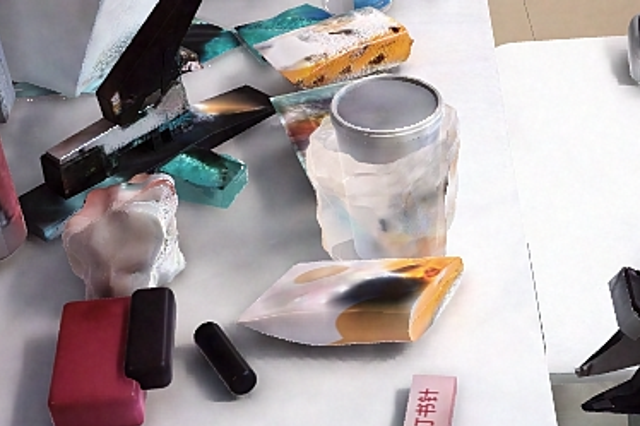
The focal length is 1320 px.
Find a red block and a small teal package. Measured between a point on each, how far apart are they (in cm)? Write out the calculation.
Red block: at (129, 331), depth ≈ 92.6 cm
Small teal package: at (207, 178), depth ≈ 110.2 cm
Gap across the image ≈ 13.1 cm
Depth gap = 110.2 − 92.6 = 17.6 cm
Straight-line distance = √(gap across the image² + depth gap²) = √(13.1² + 17.6²) = 21.9 cm
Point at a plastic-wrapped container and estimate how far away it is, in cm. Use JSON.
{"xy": [368, 170], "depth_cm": 94.5}
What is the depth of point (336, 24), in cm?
124.2
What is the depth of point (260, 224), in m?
1.085
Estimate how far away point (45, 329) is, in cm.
99.9
